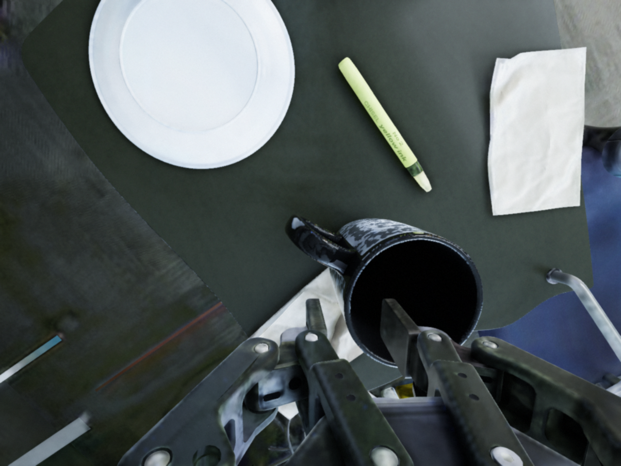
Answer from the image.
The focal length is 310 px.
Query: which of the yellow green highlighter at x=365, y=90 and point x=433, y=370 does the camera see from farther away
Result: The yellow green highlighter at x=365, y=90.
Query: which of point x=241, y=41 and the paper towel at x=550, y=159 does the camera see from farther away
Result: The paper towel at x=550, y=159.
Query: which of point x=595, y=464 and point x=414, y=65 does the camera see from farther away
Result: Point x=414, y=65.
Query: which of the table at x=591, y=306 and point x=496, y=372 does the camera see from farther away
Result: The table at x=591, y=306.
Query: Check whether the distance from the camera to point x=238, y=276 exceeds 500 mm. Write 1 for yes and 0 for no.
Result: 0
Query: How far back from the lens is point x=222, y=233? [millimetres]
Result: 332 mm.
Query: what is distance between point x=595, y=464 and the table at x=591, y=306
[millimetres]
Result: 331 mm.
